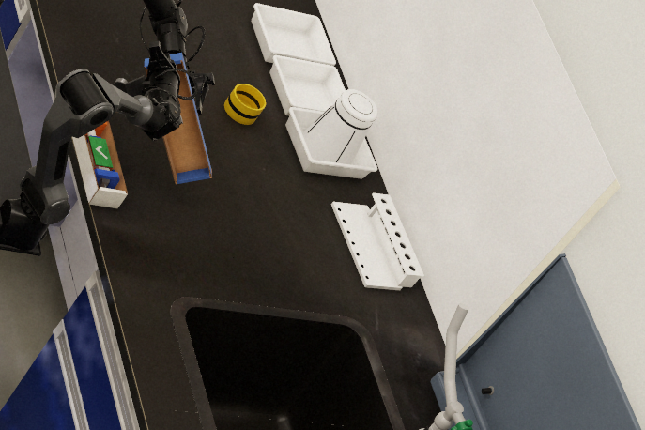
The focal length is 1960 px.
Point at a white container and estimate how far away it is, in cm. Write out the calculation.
Location: (358, 107)
Edge pixels: (340, 96), (372, 122)
Span in pixels = √((372 − 340)² + (122 − 96)²) = 41 px
Physical span ≈ 9.3 cm
Distance = focal length × physical span ÷ span in pixels = 1960 × 9.3 ÷ 41 = 444.6 cm
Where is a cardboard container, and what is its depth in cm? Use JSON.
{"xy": [101, 193], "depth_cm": 402.4}
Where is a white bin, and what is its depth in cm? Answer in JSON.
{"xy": [308, 89], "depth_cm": 468.3}
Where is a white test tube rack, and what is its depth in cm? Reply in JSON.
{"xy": [373, 259], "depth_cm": 437.7}
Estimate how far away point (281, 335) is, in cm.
416.7
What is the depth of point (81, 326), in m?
4.07
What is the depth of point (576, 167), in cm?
401.9
